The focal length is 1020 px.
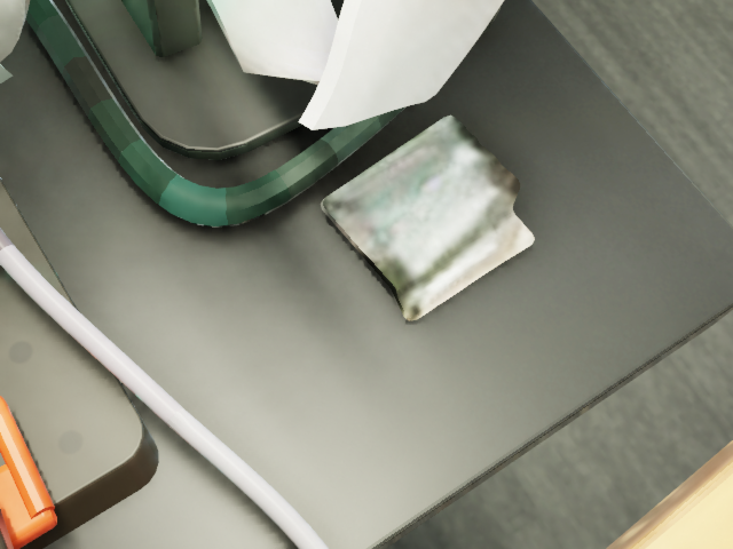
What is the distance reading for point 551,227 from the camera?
0.267 metres

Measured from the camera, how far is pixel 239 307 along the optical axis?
255 mm

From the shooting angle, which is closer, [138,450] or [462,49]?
[462,49]

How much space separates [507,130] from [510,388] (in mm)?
74

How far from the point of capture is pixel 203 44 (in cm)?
28.0

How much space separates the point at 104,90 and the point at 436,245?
96 mm

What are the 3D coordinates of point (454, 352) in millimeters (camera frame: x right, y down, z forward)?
(22, 19, 252)

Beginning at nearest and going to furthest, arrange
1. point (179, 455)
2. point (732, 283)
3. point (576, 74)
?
point (179, 455), point (732, 283), point (576, 74)

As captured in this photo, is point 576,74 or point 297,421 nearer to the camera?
point 297,421

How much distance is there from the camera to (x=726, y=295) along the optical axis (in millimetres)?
260

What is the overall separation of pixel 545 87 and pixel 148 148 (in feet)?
0.363

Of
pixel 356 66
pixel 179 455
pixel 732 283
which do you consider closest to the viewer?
pixel 356 66

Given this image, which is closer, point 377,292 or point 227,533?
point 227,533

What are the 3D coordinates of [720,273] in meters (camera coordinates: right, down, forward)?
(0.091, 0.000, 0.262)

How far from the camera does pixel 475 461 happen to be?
0.241 meters

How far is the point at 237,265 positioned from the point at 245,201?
1.7cm

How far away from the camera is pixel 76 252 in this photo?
0.260m

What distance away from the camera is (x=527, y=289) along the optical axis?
0.850ft

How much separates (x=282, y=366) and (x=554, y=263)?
0.075m

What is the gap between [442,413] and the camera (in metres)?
0.245

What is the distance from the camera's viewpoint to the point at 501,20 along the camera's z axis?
0.293 metres

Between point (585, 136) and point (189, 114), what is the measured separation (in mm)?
108

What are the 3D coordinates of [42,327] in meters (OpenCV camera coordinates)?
(-0.076, 0.012, 0.238)
